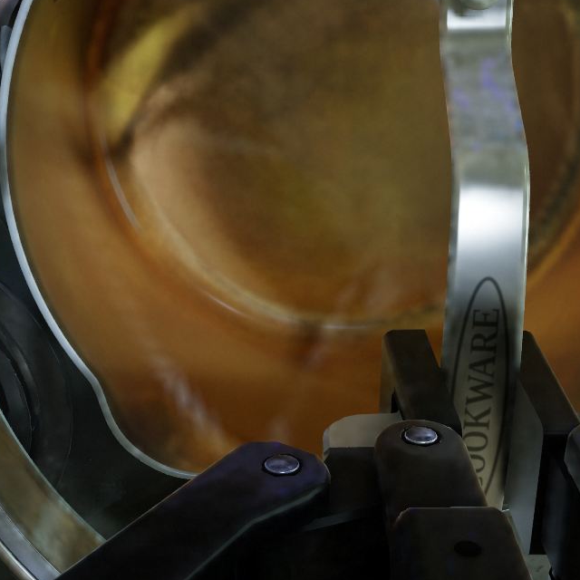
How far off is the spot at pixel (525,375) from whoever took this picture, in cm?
About 14.6 centimetres.
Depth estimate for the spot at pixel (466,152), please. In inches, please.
5.7 inches, roughly.
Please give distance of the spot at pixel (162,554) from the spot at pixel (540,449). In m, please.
It's about 0.058 metres.
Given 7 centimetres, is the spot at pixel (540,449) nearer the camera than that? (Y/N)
N
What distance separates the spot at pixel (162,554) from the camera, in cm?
It's about 10.1 centimetres away.
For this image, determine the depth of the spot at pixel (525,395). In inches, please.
Looks like 5.6 inches.
